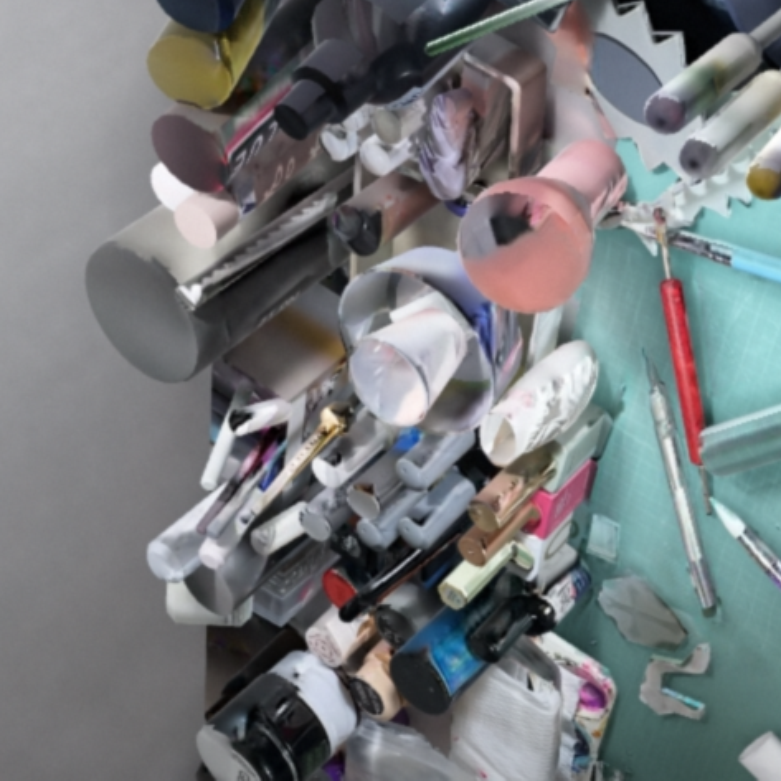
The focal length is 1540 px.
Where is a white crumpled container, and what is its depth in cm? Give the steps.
Pixel: (529, 426)
Opposite edges: (488, 458), (594, 353)
Span in the image = sqrt((594 - 488)^2 + (458 - 353)^2) = 149 px
Physical span: about 6.6 cm
Distance = focal length * physical span / span in the image = 1540 * 6.6 / 149 = 68.2 cm
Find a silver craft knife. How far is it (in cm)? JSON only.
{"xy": [681, 491], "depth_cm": 68.2}
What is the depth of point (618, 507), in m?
0.723
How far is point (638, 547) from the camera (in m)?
0.727
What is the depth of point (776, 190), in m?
0.408
